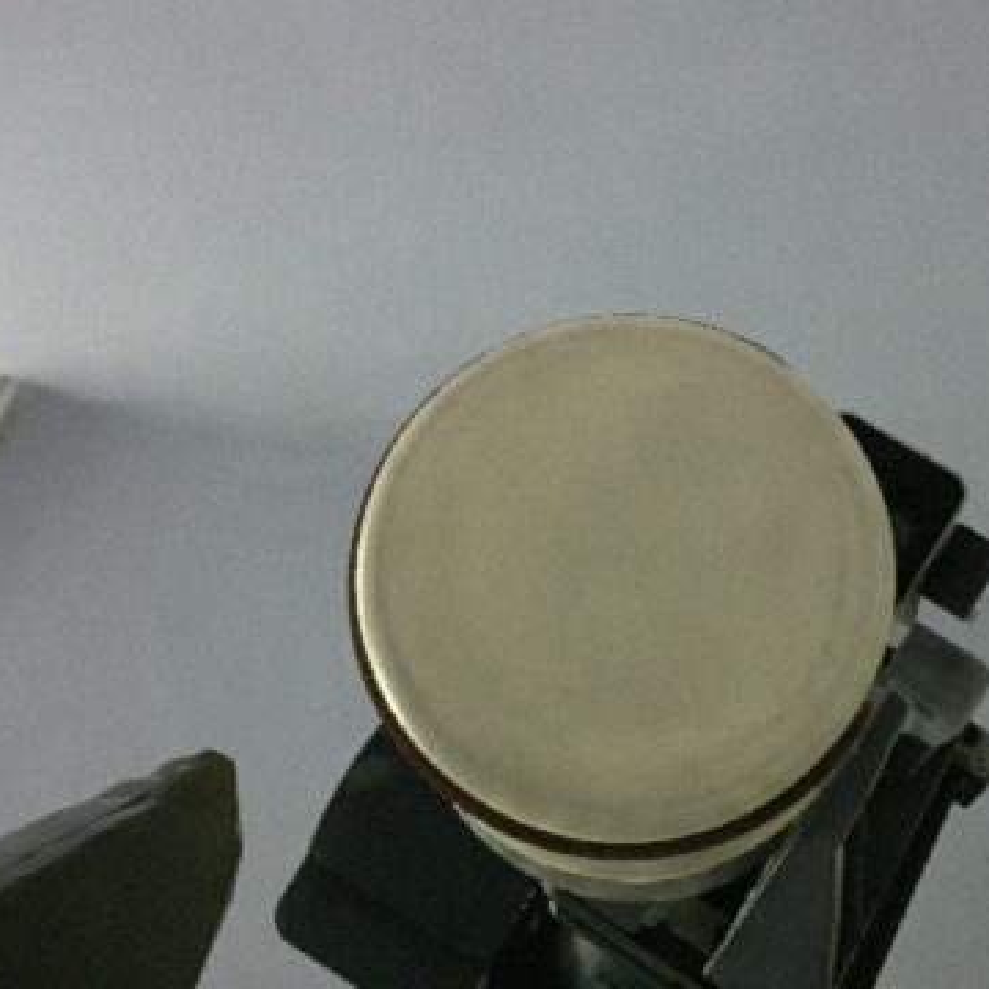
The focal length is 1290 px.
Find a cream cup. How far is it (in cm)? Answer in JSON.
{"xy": [611, 732], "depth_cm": 14.5}
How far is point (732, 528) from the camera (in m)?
0.15
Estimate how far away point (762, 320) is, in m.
0.78
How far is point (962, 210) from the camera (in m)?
0.67
